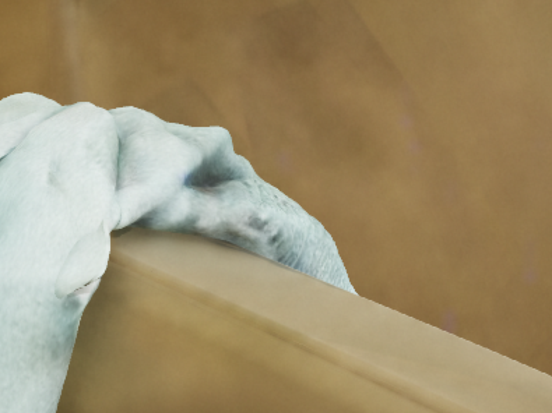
From where the camera stands, is the spot at pixel 422,311 or the light blue cloth @ 20,313 closer?
The light blue cloth @ 20,313 is nearer.
The light blue cloth @ 20,313 is how far from the spot at pixel 242,299?
About 9.1 cm apart.
Which would the camera see as farther away: the spot at pixel 492,314 or the spot at pixel 227,136?
the spot at pixel 492,314
Please tell me the depth of the spot at pixel 242,299 as seen from the camera.
90.1 cm, roughly.
